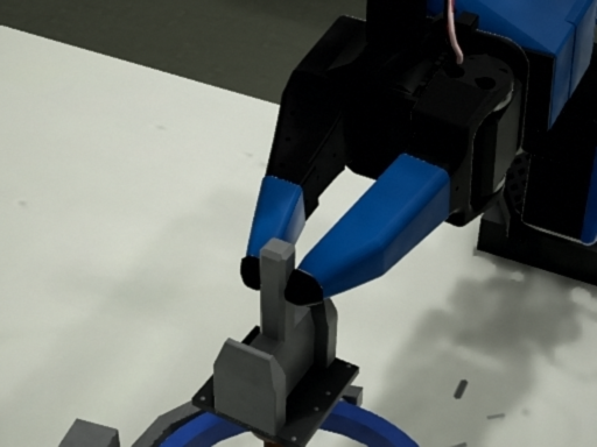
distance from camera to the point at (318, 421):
315mm
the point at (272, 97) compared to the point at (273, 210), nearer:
the point at (273, 210)
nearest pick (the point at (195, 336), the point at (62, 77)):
the point at (195, 336)
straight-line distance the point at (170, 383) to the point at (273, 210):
278mm
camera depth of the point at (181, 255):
651mm
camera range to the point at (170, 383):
570mm
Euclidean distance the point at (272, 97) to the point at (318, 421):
1914mm
